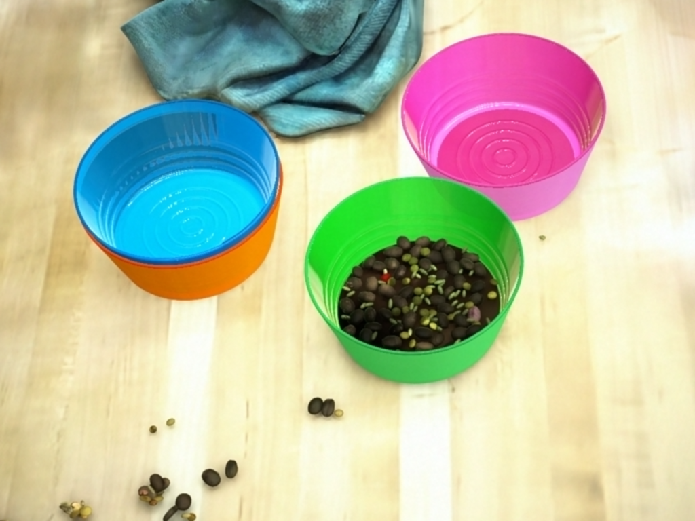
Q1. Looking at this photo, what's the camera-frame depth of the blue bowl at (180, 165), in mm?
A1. ~946 millimetres

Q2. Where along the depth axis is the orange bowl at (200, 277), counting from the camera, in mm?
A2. ~871 millimetres

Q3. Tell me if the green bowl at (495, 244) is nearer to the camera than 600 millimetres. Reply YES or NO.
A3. NO

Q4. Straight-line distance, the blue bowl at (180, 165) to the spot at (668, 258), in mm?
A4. ~295 millimetres

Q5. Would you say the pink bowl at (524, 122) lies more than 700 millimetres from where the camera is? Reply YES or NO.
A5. YES

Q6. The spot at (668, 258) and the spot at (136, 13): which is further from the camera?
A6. The spot at (136, 13)

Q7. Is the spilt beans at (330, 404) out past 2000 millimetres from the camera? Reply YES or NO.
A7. NO

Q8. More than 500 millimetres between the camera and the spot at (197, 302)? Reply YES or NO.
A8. YES

